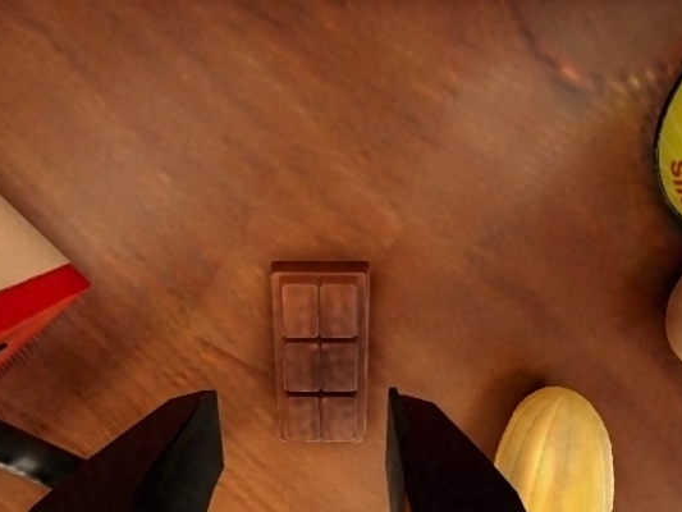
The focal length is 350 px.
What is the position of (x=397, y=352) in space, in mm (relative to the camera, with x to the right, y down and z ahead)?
(20, 35, 125)

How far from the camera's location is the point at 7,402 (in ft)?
0.433

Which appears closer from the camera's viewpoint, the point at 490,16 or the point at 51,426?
the point at 490,16

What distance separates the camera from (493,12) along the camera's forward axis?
0.096 metres

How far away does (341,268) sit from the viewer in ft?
0.365

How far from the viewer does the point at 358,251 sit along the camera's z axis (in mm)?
115

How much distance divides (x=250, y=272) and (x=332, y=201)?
1.43 inches

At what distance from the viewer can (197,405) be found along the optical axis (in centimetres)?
8.2

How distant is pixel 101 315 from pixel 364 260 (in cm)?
9.3

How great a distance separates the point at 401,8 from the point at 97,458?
125mm

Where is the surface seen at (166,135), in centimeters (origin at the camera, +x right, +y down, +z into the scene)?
(-5.3, -3.6, 10.5)

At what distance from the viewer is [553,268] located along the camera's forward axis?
4.57 inches

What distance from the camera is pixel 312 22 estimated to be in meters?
0.097

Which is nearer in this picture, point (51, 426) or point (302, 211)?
point (302, 211)

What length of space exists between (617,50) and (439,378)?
11.4 centimetres

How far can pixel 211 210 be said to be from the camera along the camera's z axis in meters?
0.112
